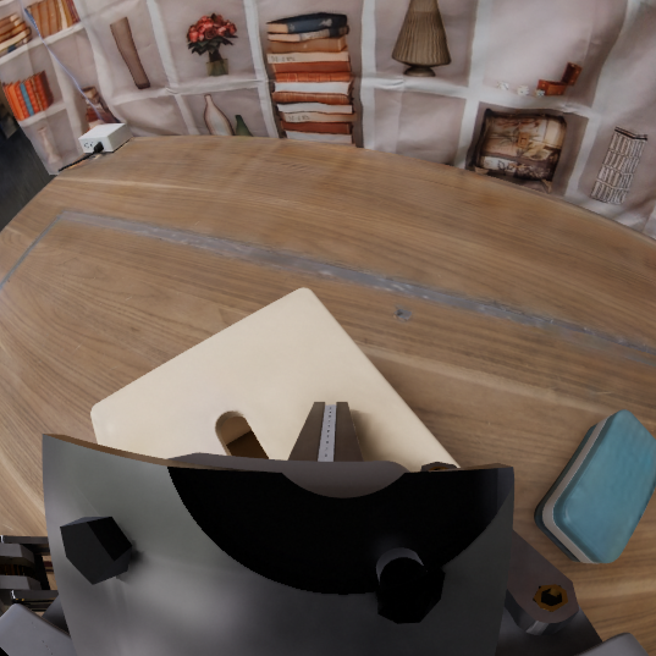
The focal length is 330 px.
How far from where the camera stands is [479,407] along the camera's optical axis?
25.7 centimetres

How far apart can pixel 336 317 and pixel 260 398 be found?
16.7 cm

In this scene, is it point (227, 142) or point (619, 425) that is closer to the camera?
point (619, 425)

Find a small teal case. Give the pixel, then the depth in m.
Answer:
(611, 494), 0.160 m

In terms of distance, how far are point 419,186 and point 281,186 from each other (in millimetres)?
192

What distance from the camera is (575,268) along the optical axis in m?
0.33

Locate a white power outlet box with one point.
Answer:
(109,139)

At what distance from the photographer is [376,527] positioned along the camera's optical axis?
15 millimetres

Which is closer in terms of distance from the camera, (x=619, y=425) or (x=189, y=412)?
(x=189, y=412)

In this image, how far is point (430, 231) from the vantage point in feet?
1.22

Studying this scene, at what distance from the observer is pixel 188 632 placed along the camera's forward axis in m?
0.01

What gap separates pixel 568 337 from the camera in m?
0.28

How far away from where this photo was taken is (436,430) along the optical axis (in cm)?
25.0

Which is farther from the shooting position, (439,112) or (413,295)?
(439,112)

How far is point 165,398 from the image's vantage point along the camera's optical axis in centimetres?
15.7

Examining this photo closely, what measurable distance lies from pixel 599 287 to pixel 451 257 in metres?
0.20

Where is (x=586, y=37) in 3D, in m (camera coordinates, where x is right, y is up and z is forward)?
(0.309, 0.343, 0.199)

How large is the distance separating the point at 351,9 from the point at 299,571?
514mm

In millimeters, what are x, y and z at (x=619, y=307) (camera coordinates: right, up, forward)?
(356, 18, 298)
